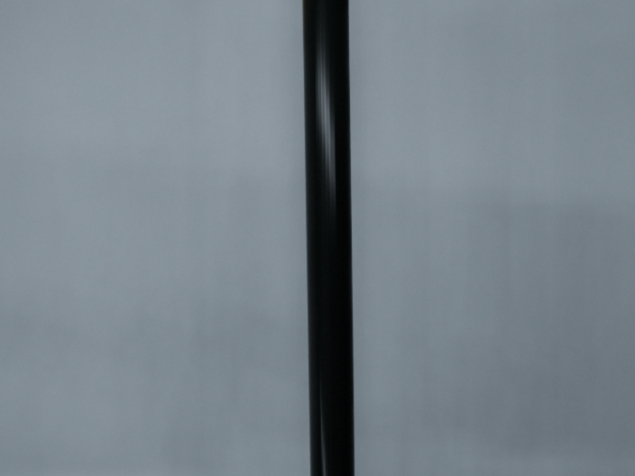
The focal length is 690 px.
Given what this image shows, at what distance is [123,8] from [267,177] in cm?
4.1

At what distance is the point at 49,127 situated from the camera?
13.0cm

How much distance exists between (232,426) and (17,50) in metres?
0.082

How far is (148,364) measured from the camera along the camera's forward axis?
13.4 centimetres

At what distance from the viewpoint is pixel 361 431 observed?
0.134 meters

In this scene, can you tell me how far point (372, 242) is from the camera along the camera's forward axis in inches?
5.14

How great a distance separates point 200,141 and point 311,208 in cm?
5.2

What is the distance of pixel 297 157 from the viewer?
0.425ft

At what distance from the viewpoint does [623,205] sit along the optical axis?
0.129 meters

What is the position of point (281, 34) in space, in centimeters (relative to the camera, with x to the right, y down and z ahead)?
(-0.7, -3.7, 12.8)

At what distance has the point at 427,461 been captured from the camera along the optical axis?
0.440ft

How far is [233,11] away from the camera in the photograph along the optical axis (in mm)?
127

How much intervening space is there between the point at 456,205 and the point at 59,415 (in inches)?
3.42

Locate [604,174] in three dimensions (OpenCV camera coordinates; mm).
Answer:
(53, -12, 128)

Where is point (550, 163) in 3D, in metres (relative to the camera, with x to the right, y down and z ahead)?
(0.043, -0.014, 0.129)

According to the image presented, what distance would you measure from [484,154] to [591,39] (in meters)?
0.028

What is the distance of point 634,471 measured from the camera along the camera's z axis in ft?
0.437
